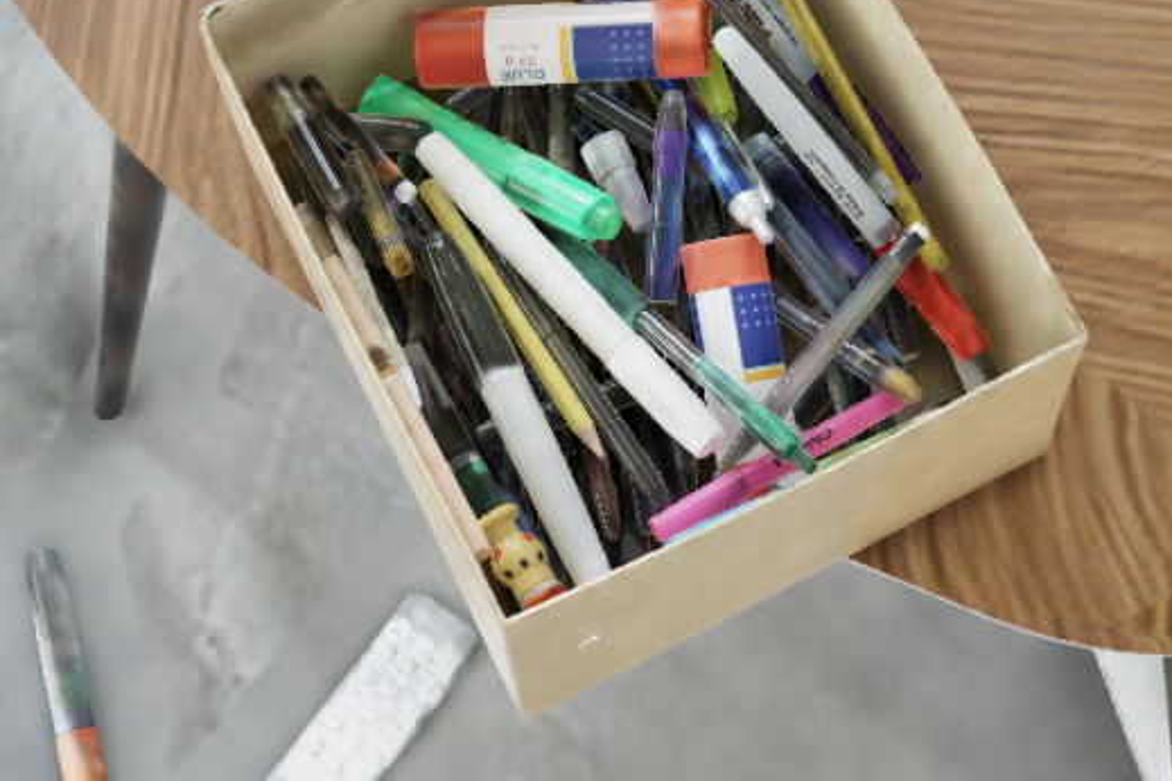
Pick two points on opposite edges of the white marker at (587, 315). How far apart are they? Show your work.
True size ≈ 14.5 cm
Edges: (421, 142), (715, 448)
Apparent size = √((715 − 421)² + (448 − 142)²) = 424 px
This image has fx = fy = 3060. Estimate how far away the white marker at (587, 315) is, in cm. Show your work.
Distance = focal length × true size / apparent size = 3060 × 14.5 / 424 = 104.6 cm
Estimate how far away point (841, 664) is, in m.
1.484
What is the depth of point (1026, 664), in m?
1.487
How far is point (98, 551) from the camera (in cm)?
151.4
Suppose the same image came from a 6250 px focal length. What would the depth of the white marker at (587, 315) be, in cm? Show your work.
Distance = focal length × true size / apparent size = 6250 × 14.5 / 424 = 213.7 cm
